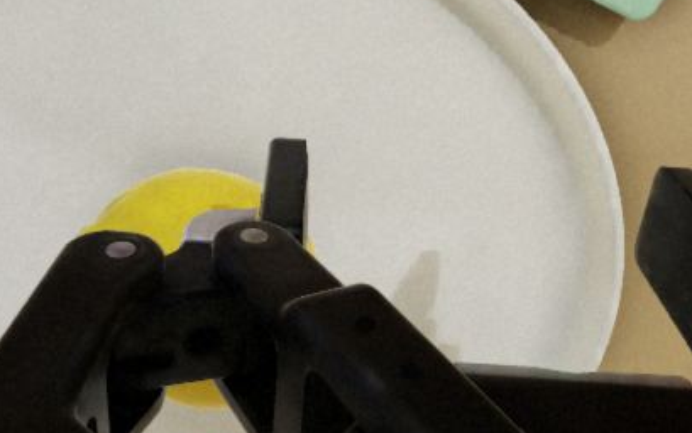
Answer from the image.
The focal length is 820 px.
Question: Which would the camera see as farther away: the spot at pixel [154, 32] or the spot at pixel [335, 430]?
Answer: the spot at pixel [154, 32]

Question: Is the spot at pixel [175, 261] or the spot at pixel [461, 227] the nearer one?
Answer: the spot at pixel [175, 261]

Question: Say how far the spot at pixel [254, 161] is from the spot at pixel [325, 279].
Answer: 15.4 cm

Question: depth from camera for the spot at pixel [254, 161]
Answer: 25.9 cm

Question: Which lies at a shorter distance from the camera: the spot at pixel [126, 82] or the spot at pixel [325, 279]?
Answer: the spot at pixel [325, 279]

